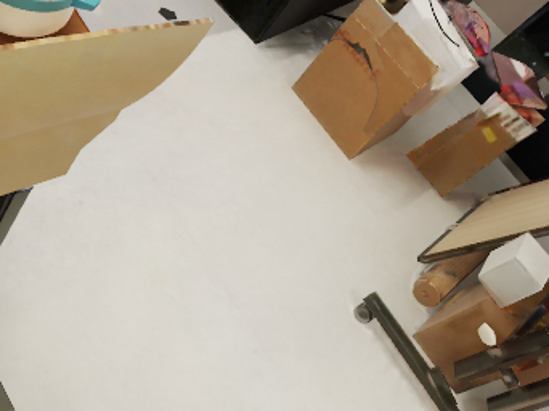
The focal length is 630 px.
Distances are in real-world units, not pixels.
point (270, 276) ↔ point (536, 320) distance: 0.60 meters.
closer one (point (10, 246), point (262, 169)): Point (10, 246).
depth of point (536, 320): 1.53 meters.
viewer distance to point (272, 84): 1.98 meters.
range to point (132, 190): 1.49 meters.
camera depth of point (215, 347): 1.41 meters.
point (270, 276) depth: 1.60 meters.
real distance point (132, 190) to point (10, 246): 0.33 meters.
